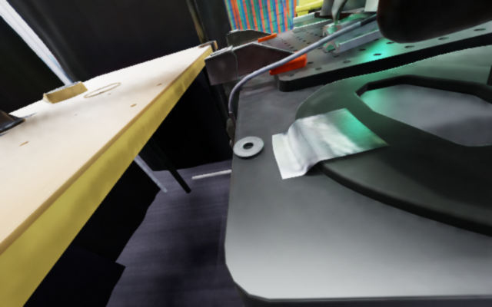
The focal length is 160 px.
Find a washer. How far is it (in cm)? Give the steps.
Position in the image: (254, 140)
Edges: (234, 152), (263, 143)
Span in the image = sqrt((263 - 234)^2 + (152 - 143)^2) = 30 px
Physical span: about 1.9 cm
Distance from the camera = focal length * physical span / span in the image = 160 * 1.9 / 30 = 10.1 cm
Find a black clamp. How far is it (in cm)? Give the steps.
Position in the image: (249, 35)
Edges: (226, 40), (266, 32)
Span in the image = sqrt((266 - 226)^2 + (40 - 32)^2) = 41 px
Physical span: about 8.5 cm
Distance from the camera = focal length * physical span / span in the image = 160 * 8.5 / 41 = 33.2 cm
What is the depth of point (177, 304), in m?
0.745
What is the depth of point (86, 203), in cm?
11.2
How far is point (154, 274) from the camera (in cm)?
86.6
